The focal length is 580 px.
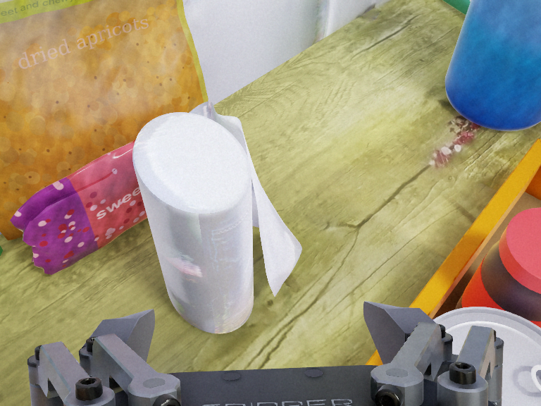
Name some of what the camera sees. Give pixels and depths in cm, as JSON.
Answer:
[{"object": "white roll", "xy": [202, 280], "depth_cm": 36.3}, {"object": "purple red packet", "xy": [90, 205], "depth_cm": 41.6}]

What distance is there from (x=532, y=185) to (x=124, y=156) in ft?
1.116

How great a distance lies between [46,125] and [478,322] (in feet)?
1.047

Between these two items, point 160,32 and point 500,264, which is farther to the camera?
point 160,32

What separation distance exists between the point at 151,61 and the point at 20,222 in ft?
0.499

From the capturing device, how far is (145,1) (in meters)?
0.422

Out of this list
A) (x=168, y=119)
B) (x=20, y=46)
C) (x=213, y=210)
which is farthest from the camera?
(x=20, y=46)

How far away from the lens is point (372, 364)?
36.3 cm

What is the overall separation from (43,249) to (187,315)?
11.5 cm

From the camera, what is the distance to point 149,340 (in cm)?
21.3

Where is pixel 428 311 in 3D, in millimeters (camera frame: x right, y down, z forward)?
(104, 72, 386)

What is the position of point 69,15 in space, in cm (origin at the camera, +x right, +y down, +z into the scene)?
(-13.6, -12.7, 38.8)

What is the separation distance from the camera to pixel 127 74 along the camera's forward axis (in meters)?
0.433

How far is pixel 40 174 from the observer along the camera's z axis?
0.432 metres

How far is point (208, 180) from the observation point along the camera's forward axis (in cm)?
31.8

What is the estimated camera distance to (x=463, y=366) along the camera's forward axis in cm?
12.2

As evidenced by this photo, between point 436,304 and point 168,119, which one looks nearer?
point 168,119

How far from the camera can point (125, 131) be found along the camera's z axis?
0.448 metres
